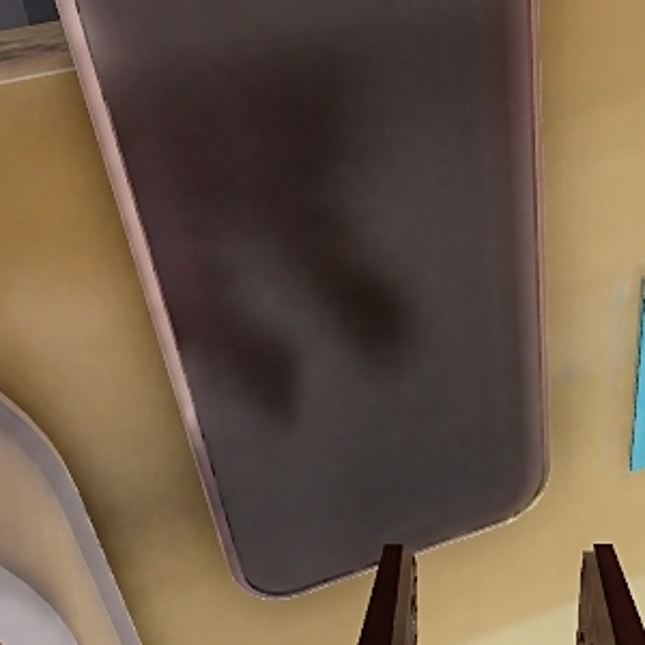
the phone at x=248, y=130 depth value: 181 millimeters
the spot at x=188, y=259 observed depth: 188 millimeters
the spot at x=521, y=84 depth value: 191 millimeters
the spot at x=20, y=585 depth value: 163 millimeters
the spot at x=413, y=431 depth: 221 millimeters
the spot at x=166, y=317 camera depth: 191 millimeters
